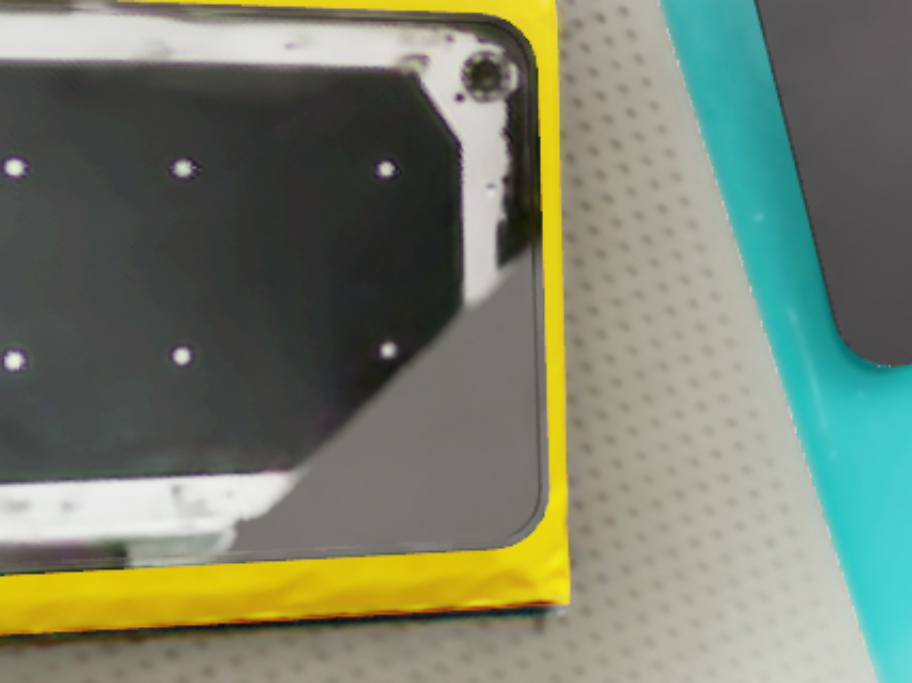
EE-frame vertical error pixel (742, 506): Down by 1.9 centimetres
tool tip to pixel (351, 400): 4.7 centimetres
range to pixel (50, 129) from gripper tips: 3.8 centimetres
